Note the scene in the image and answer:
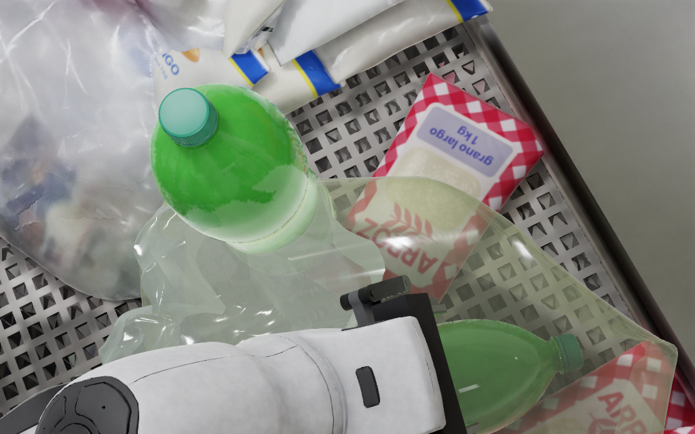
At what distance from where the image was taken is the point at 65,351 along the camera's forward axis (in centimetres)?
78.3

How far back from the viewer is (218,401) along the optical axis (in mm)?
365

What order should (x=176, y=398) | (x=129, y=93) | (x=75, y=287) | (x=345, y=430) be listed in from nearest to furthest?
(x=176, y=398) → (x=345, y=430) → (x=129, y=93) → (x=75, y=287)

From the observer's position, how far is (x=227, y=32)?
2.369 feet

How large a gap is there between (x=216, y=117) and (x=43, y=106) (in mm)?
352

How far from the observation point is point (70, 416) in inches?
13.83

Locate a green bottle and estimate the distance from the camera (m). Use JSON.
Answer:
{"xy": [241, 171], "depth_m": 0.485}

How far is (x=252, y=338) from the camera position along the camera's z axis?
1.470ft

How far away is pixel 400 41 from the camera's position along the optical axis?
2.466 feet

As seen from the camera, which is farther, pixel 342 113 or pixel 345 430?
pixel 342 113

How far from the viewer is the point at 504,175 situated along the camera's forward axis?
734 millimetres

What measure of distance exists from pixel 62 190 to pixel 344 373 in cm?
42.8

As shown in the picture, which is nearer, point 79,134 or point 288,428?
point 288,428

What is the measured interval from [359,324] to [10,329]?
428 millimetres

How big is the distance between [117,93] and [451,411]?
459 mm

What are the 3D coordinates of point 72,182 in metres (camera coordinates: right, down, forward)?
(-0.260, -0.032, 0.745)

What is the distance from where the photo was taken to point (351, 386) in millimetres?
432

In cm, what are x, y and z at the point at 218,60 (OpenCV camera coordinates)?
(-11.8, -14.4, 72.5)
